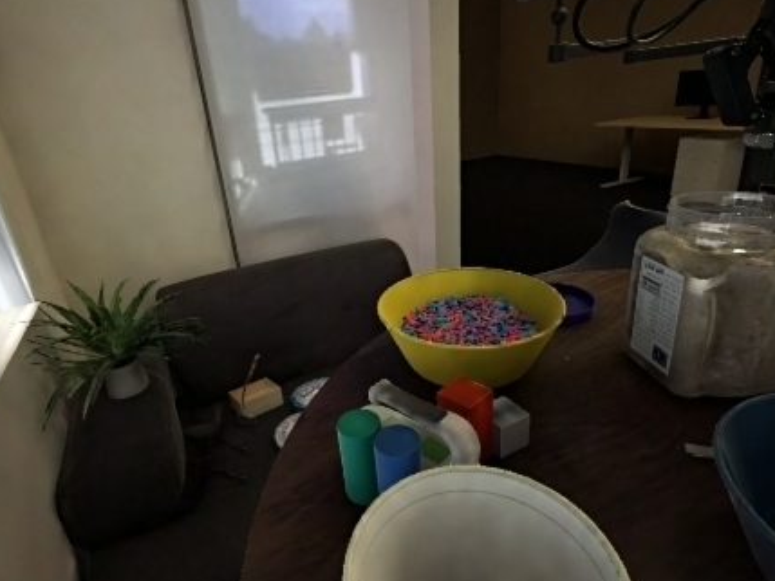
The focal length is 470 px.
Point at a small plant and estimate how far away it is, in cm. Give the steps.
Pixel: (120, 367)
Edge pixels: (90, 296), (134, 394)
Size in pixels = sqrt((134 - 90)^2 + (394 - 296)^2) = 107 px
Actual size: about 28.9 cm
Distance = focal length * actual size / size in pixels = 470 * 28.9 / 107 = 126.9 cm
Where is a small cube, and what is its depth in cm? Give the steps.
Pixel: (517, 432)
Edge pixels: (511, 402), (511, 452)
Size in pixels = 452 - 402 = 50 px
Actual size: about 3.7 cm
Distance = focal length * actual size / size in pixels = 470 * 3.7 / 50 = 34.8 cm
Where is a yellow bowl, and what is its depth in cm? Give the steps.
Pixel: (477, 368)
Edge pixels: (384, 323), (554, 330)
Size in pixels = sqrt((554 - 384)^2 + (330 - 323)^2) = 170 px
Actual size: about 14.3 cm
Distance = focal length * actual size / size in pixels = 470 * 14.3 / 170 = 39.5 cm
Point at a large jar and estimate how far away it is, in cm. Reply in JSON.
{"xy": [707, 260], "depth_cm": 34.8}
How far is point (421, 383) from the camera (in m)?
0.447
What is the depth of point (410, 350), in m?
0.416
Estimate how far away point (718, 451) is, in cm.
25.1
